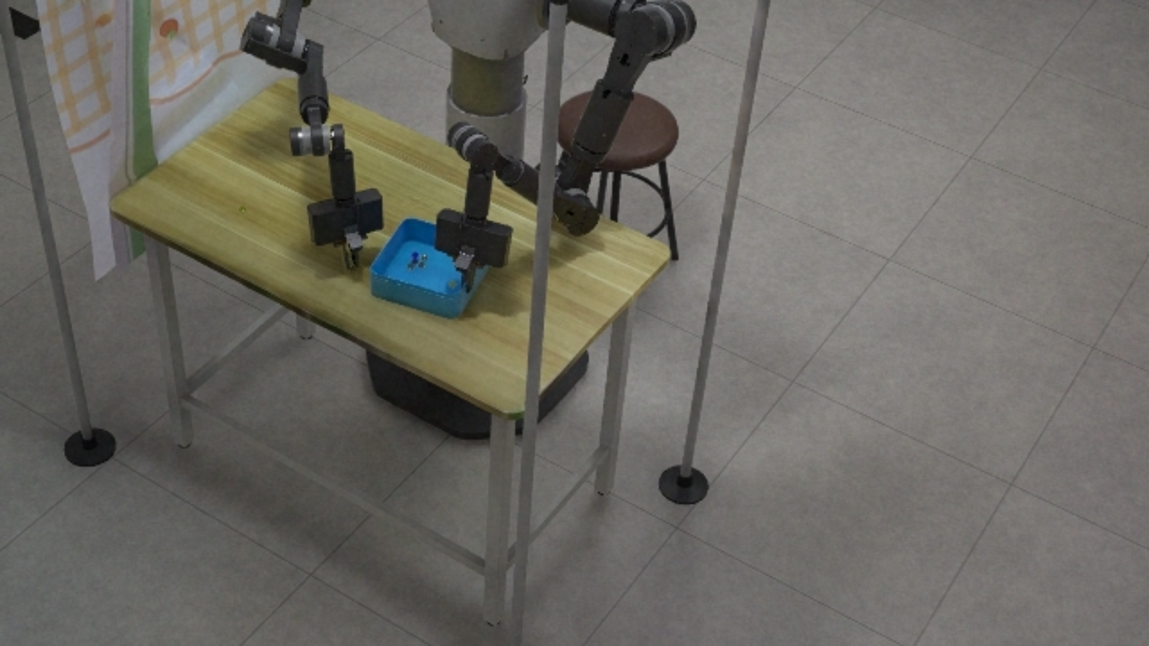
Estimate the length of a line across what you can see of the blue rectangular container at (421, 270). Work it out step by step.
Physical size ~ 20.8 cm
Edges: (384, 247), (468, 300)
Apparent size = sqrt((468 - 384)**2 + (300 - 247)**2) = 99 px
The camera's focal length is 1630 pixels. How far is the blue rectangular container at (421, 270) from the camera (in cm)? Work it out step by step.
Distance = focal length * physical size / apparent size = 1630 * 20.8 / 99 = 342.5 cm
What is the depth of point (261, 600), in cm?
358.2
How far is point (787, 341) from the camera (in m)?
4.31
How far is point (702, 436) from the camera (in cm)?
403.2
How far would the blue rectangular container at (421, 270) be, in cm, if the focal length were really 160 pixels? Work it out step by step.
Distance = focal length * physical size / apparent size = 160 * 20.8 / 99 = 33.6 cm
